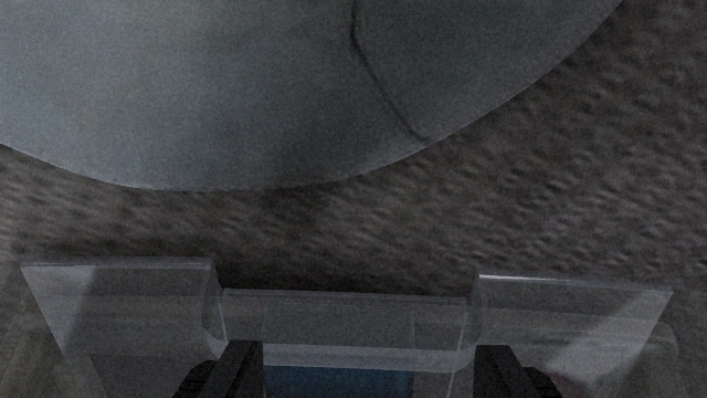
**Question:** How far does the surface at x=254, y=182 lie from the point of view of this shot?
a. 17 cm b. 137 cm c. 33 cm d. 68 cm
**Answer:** a. 17 cm

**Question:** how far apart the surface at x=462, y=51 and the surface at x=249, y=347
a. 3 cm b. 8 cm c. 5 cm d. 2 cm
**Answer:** b. 8 cm

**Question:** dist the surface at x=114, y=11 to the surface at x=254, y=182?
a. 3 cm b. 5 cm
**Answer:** b. 5 cm

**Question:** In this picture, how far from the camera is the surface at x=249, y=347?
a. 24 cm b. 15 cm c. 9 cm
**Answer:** b. 15 cm

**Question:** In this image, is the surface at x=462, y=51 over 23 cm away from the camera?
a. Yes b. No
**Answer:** b. No

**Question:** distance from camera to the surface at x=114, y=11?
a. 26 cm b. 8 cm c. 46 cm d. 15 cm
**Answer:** d. 15 cm

